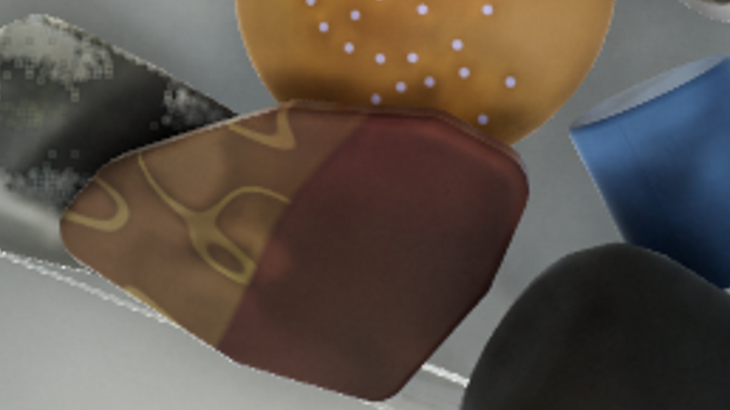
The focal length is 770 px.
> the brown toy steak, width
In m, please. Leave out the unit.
0.063
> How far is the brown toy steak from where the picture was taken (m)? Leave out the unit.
0.133
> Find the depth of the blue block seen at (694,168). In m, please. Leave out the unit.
0.116
